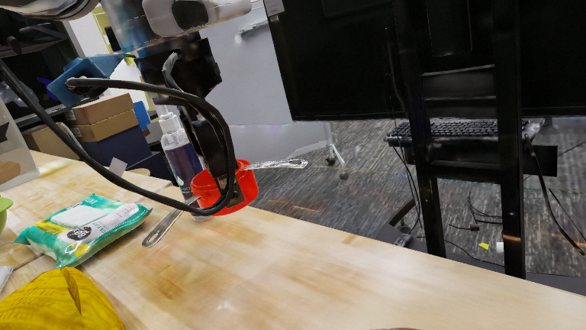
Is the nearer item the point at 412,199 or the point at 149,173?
the point at 412,199

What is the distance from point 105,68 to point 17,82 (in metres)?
0.066

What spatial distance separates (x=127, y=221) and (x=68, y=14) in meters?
0.353

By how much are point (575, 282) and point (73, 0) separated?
151.2 cm

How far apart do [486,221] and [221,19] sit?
2.007 m

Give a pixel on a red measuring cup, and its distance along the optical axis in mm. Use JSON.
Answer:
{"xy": [272, 163], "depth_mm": 405}

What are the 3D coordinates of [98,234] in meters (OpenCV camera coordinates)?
(-0.314, 0.113, 0.593)

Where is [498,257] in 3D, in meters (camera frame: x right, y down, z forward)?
(0.944, 0.426, 1.685)

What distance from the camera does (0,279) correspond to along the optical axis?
0.583 meters

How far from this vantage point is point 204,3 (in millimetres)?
297

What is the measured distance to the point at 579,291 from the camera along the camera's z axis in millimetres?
1162

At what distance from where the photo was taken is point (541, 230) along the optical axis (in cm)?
177.5

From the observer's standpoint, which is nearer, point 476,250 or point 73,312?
point 73,312

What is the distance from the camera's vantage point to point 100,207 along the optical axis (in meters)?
0.696

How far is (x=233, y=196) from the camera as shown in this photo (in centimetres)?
33.4

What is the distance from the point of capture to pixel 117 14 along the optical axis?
12.45 inches

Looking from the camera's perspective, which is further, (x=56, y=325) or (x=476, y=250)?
(x=476, y=250)

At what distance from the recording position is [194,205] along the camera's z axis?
59.8 centimetres
